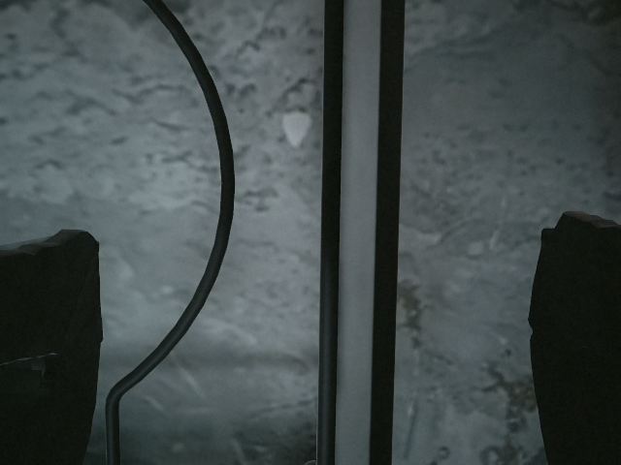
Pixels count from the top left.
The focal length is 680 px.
To grasp pixel <94, 109>, the jaws have to slide left.
The planar move that aligns the end effector with pixel <34, 10> is 2 inches to the left and 1 inch up.
To face pixel <43, 76> head-on, the hand should translate 2 inches to the left and 0 inches up.
